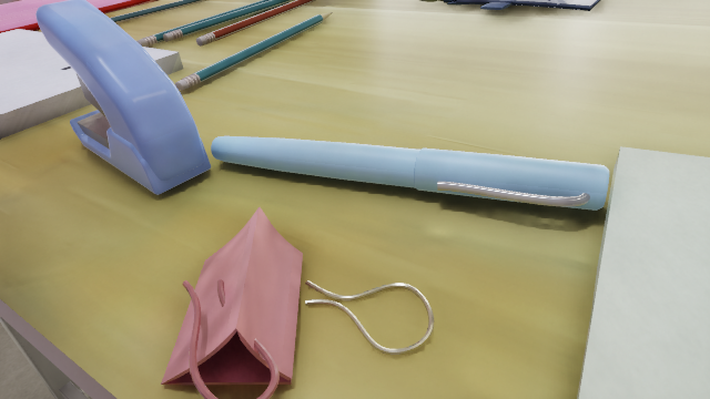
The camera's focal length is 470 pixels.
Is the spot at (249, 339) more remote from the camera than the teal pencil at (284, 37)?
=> no
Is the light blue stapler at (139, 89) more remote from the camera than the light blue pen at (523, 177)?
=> yes
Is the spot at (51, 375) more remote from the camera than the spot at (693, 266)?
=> yes
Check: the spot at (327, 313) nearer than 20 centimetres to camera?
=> yes
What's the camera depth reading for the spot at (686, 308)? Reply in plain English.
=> It's about 10.7 centimetres away.
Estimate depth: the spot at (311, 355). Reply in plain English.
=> About 11.3 centimetres.
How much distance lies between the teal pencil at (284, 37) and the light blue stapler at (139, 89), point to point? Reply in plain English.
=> I get 20.2 centimetres.
